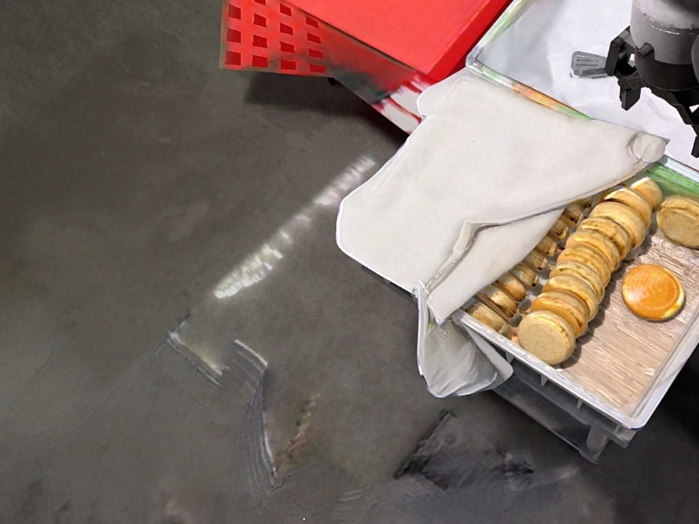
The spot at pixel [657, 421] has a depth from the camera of 1.89 metres.
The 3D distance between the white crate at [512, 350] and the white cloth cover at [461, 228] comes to 0.23 metres.
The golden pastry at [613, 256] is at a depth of 1.20 metres.
